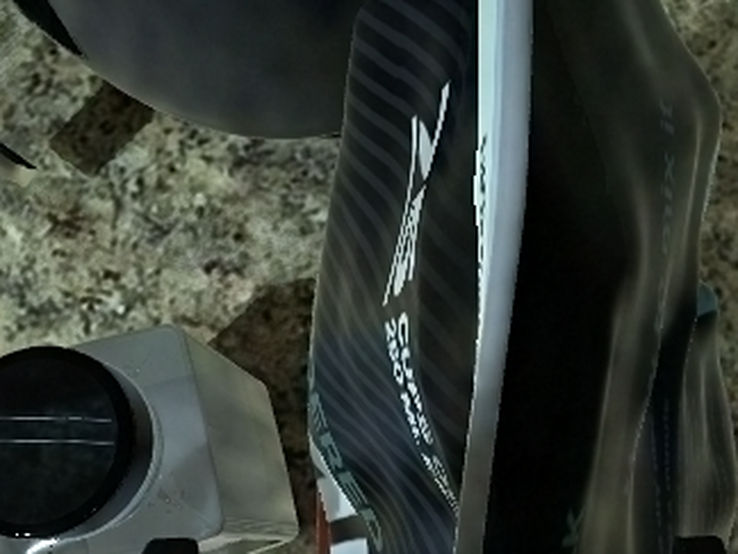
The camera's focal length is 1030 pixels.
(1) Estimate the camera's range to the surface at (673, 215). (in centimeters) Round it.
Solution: The range from the camera to the surface at (673, 215) is 23 cm.
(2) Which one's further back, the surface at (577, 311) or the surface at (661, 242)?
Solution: Of the surface at (577, 311) and the surface at (661, 242), the one farther from the camera is the surface at (661, 242).
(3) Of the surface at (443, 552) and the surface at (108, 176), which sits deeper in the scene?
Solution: Of the surface at (443, 552) and the surface at (108, 176), the more distant from the viewpoint is the surface at (108, 176).
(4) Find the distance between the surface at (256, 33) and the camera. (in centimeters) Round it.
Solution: The range from the camera to the surface at (256, 33) is 37 cm.
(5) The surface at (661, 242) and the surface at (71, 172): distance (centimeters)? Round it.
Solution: The straight-line distance between the surface at (661, 242) and the surface at (71, 172) is 36 cm.
